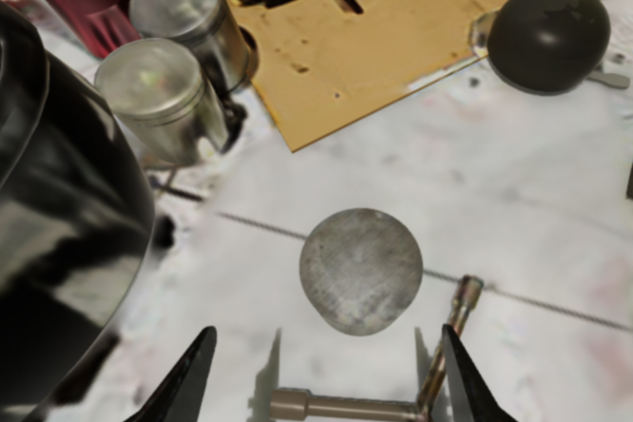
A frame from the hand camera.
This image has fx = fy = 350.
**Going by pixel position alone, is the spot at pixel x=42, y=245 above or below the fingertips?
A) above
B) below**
A

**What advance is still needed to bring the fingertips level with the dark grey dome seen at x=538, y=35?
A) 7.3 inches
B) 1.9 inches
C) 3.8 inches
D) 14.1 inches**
A

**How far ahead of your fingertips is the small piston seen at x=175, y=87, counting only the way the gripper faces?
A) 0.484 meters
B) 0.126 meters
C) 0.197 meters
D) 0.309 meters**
B

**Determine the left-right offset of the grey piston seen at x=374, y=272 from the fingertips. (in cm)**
1.6 centimeters right

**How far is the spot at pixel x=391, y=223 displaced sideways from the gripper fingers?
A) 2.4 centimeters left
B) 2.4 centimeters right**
B

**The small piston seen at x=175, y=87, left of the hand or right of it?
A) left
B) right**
A

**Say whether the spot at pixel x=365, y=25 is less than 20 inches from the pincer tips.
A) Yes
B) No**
A

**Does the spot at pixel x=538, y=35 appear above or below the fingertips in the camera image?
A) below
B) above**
B

